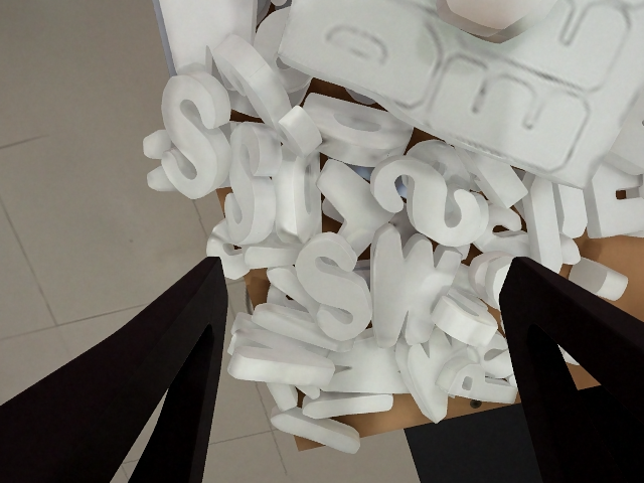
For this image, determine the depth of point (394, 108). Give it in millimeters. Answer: 181
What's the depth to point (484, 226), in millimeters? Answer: 244
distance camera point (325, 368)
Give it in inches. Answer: 9.8
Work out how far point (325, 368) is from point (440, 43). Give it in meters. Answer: 0.177
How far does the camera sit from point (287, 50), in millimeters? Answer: 173
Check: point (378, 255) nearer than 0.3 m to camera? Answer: yes
